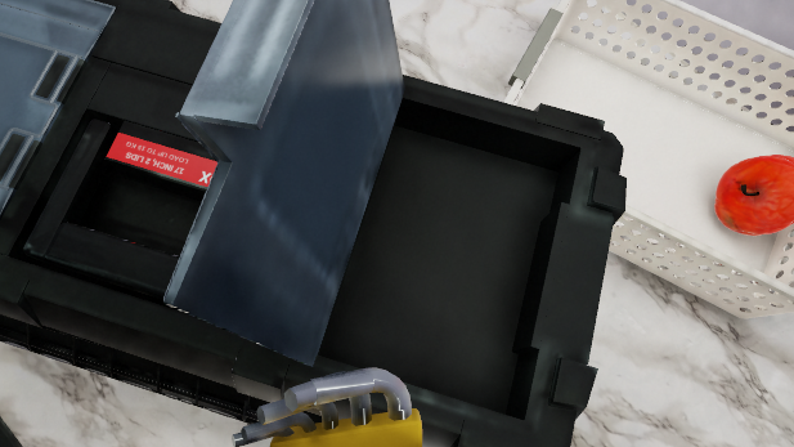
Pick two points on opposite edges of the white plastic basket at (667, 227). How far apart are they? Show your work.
Physical size ≈ 21.9 cm
Edges: (645, 269), (750, 32)
Size in pixels = √((750 - 645)² + (269 - 32)²) = 259 px
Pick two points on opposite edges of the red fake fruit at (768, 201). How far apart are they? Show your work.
Physical size ≈ 6.6 cm
Edges: (763, 155), (772, 233)
Size in pixels = √((772 - 763)² + (233 - 155)²) = 79 px
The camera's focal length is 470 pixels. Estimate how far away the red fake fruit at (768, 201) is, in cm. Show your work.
Depth = focal length · physical size / size in pixels = 470 · 6.6 / 79 = 39.3 cm
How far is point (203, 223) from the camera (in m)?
0.110
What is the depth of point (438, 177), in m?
0.251
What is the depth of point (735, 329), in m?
0.416
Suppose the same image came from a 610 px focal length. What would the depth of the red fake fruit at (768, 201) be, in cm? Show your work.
Depth = focal length · physical size / size in pixels = 610 · 6.6 / 79 = 51.0 cm
